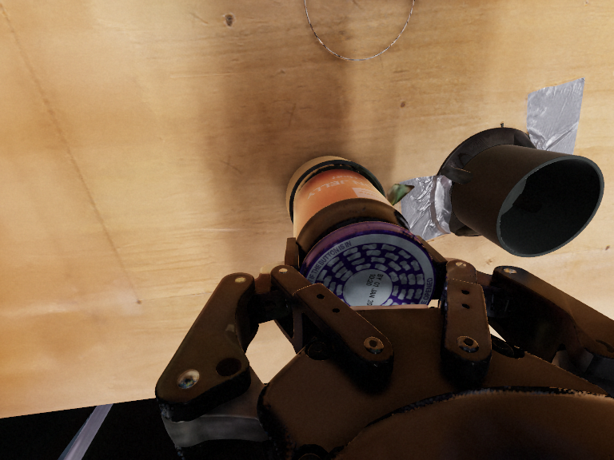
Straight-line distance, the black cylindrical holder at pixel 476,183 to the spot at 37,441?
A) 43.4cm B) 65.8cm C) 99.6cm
B)
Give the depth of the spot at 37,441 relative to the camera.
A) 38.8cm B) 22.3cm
A)
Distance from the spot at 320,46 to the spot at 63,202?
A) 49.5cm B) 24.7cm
B)
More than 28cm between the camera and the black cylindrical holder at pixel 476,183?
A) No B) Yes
A)
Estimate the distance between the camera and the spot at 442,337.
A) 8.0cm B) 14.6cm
A)
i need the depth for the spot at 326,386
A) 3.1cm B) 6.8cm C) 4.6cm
B)
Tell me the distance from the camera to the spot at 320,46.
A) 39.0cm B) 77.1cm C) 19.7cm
C)
